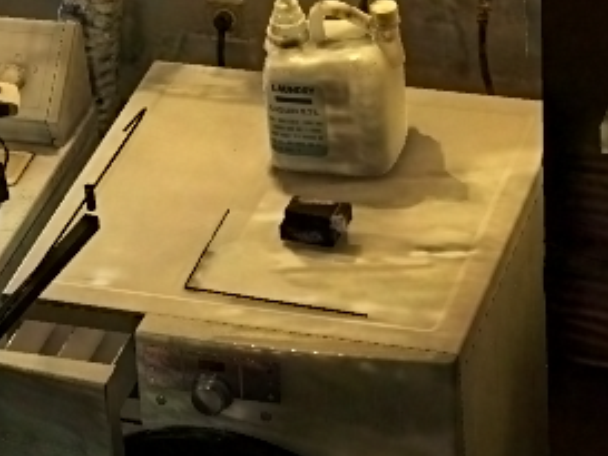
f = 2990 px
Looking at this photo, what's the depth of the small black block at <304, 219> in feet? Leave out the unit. 14.2
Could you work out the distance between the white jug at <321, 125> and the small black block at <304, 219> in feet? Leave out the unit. 0.6
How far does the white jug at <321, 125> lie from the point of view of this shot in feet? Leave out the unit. 14.5
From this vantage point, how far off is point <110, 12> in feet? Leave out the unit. 16.0
